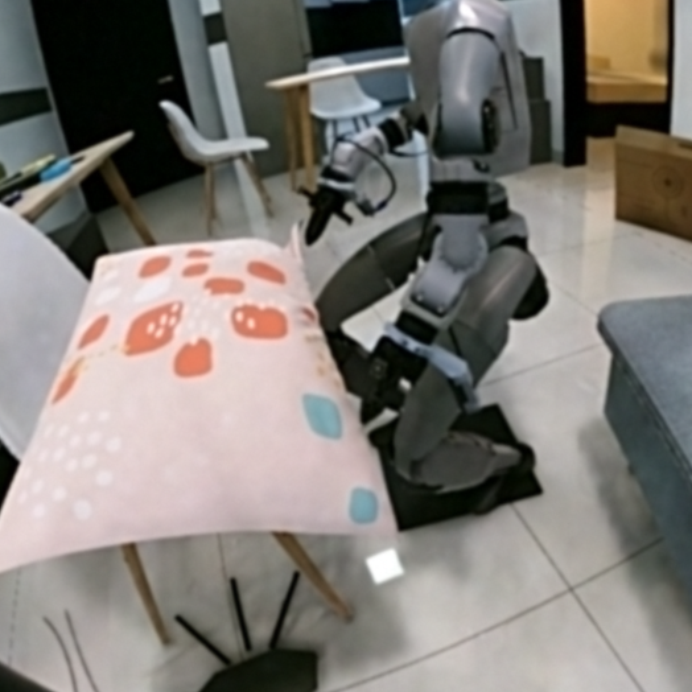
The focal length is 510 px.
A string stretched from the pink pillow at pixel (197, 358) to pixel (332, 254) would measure 68.6 inches.
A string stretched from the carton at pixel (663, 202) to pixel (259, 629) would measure 83.3 inches.
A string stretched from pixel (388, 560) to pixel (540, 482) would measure 14.1 inches.
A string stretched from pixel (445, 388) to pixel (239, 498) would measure 14.6 inches.
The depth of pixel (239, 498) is 17.3 inches.
